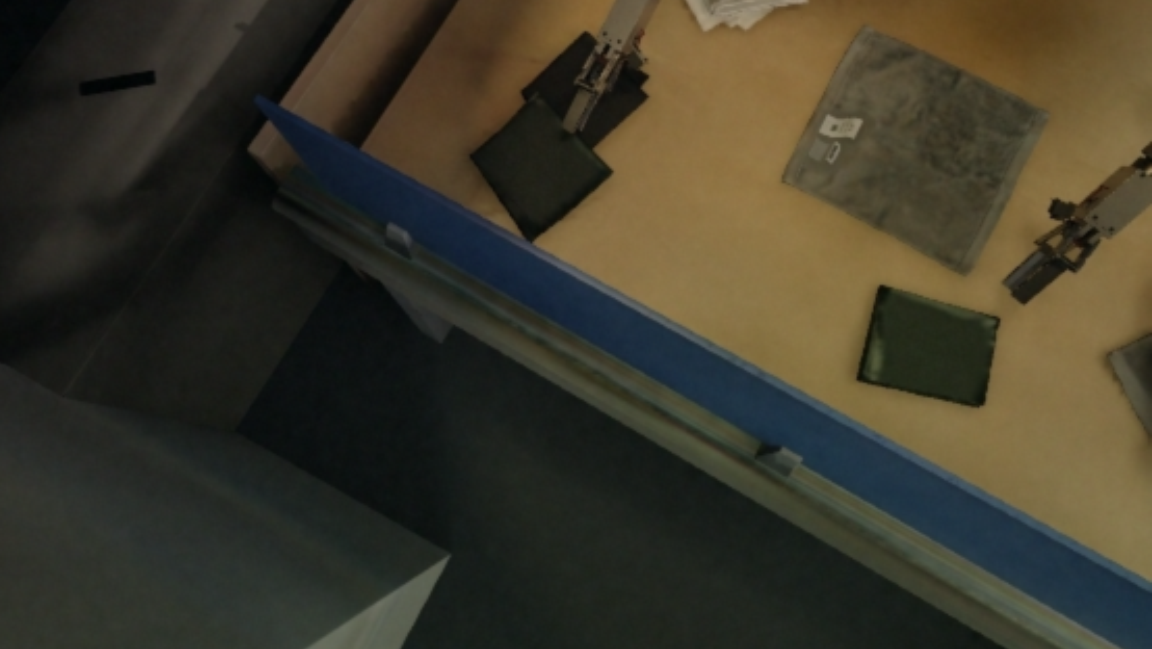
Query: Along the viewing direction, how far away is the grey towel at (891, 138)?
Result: 1.24 metres.
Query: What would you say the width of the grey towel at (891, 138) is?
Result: 0.31 metres.
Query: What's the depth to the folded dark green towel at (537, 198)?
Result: 1.24 metres.
